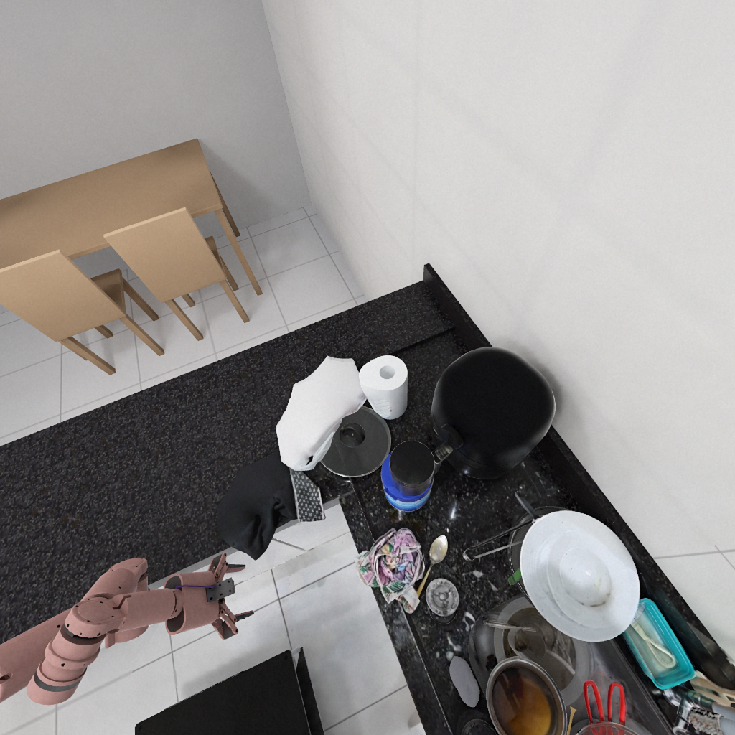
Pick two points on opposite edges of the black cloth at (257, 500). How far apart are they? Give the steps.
Real size ≈ 19.6 cm
Edges: (234, 478), (282, 525)
Apparent size = √((282 − 234)² + (525 − 478)²) = 67 px
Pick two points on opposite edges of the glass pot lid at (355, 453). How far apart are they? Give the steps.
Real size ≈ 21.3 cm
Edges: (343, 476), (378, 414)
Apparent size = √((378 − 343)² + (476 − 414)²) = 71 px
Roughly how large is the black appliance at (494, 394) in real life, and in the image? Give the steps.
Real size ≈ 33.9 cm
Edges: (485, 479), (500, 348)
Apparent size = √((500 − 485)² + (479 − 348)²) = 132 px
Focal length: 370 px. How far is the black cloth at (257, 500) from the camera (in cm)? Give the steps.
Distance = focal length × real size ÷ apparent size = 370 × 19.6 ÷ 67 = 108.2 cm
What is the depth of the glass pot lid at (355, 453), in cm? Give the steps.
Distance = focal length × real size ÷ apparent size = 370 × 21.3 ÷ 71 = 111.0 cm
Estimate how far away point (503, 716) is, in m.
0.816
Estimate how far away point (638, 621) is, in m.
0.820
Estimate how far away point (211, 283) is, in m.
2.179
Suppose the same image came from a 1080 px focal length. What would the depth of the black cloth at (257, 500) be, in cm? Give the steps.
Distance = focal length × real size ÷ apparent size = 1080 × 19.6 ÷ 67 = 315.9 cm
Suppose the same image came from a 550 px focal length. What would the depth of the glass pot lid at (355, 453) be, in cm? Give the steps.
Distance = focal length × real size ÷ apparent size = 550 × 21.3 ÷ 71 = 165.0 cm
